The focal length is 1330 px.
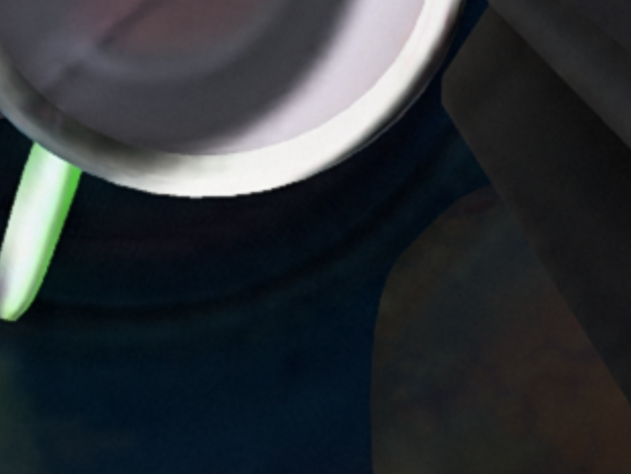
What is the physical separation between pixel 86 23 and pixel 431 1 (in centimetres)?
3.2

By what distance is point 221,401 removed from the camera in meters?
0.270

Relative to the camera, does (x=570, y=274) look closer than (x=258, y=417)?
Yes

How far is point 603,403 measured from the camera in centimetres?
19.5

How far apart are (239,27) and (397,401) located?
0.132 meters

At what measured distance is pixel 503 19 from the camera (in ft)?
0.407

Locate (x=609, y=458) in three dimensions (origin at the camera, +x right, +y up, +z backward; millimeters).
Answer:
(39, -30, -184)

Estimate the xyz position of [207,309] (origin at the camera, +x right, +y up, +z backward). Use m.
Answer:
(-0.025, -0.016, -0.303)

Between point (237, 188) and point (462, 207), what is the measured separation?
17.0 cm

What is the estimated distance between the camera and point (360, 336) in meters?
0.280

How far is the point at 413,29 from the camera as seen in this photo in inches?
4.98

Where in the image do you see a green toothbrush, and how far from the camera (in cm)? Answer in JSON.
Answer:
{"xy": [31, 256], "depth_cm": 28.5}

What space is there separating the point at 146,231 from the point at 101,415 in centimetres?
5.0

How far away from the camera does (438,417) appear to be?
0.749 ft

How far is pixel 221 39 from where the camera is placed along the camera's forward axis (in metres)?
0.125

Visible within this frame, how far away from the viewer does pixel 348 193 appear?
303mm
